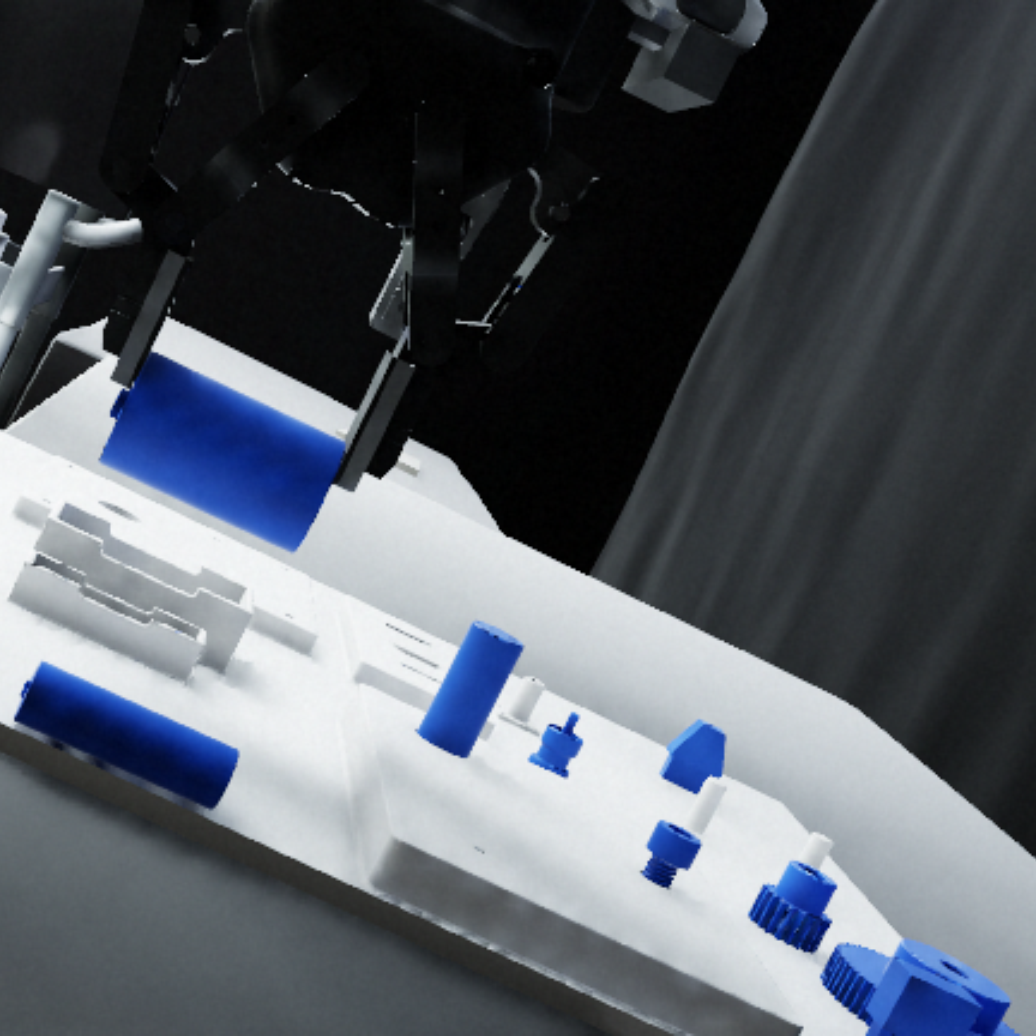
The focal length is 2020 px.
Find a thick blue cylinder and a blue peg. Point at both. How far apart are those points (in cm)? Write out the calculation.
Thick blue cylinder: at (171, 447), depth: about 52.5 cm
Blue peg: at (447, 720), depth: about 56.2 cm
Difference in the image plane: about 10.6 cm
Depth difference = 56.2 - 52.5 = 3.7 cm
Total distance = sqrt(difference in the image plane^2 + depth difference^2) = sqrt(10.6^2 + 3.7^2) = 11.2 cm
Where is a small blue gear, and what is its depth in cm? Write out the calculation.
Position in the image: (804, 898)
Edge pixels: (762, 887), (831, 921)
Apparent size = sqrt((831 - 762)^2 + (921 - 887)^2) = 77 px
Physical size: about 2.3 cm
Distance = focal length * physical size / apparent size = 2020 * 2.3 / 77 = 60.3 cm
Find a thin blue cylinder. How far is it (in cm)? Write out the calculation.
Position in the image: (104, 732)
Edge pixels: (23, 688), (229, 782)
Apparent size = sqrt((229 - 23)^2 + (782 - 688)^2) = 226 px
Physical size: about 5.0 cm
Distance = focal length * physical size / apparent size = 2020 * 5.0 / 226 = 44.7 cm
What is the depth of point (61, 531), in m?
0.581
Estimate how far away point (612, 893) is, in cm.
49.6
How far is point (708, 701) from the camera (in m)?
1.108
